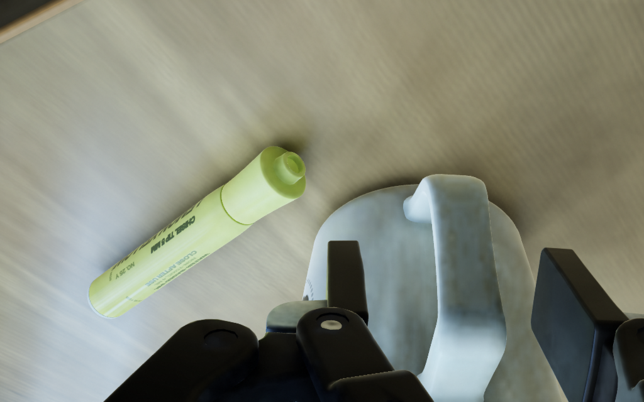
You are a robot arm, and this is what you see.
range to the yellow marker at (213, 222) - 238 mm
distance camera to the point at (326, 245) - 240 mm
farther of the point at (177, 107) and the point at (160, 366) - the point at (177, 107)
